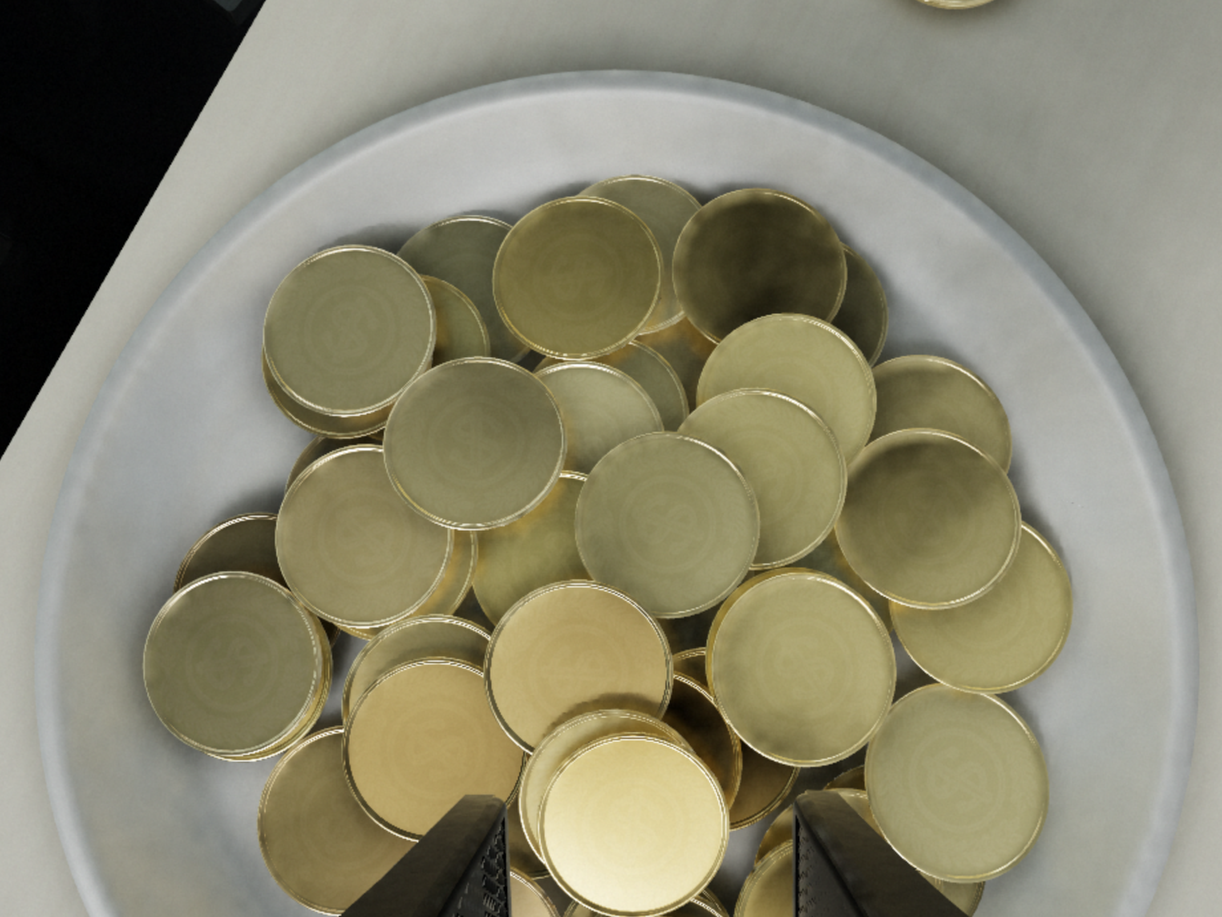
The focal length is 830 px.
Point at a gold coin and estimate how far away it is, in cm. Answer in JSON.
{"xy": [639, 843], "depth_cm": 14.5}
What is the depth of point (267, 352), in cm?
15.9
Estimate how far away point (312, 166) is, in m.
0.15
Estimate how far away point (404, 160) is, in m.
0.16
